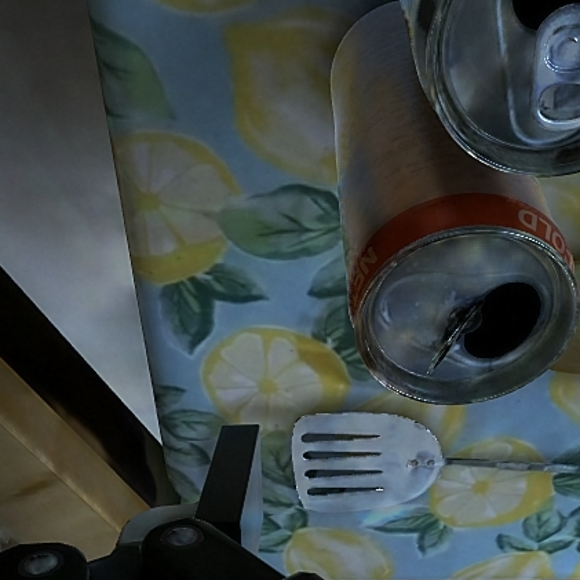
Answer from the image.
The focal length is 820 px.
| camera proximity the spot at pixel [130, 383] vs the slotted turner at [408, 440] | the slotted turner at [408, 440] |
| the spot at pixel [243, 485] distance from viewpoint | 130 mm |
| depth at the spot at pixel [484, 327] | 220 mm |
